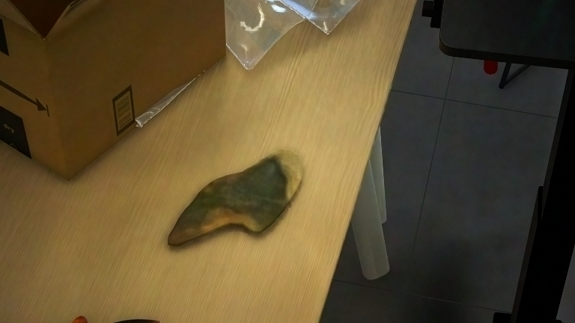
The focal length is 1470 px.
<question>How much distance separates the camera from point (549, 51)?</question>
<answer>about 6.6 feet</answer>
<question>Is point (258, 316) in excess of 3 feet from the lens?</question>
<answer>yes</answer>
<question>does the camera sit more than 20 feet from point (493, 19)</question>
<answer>no</answer>
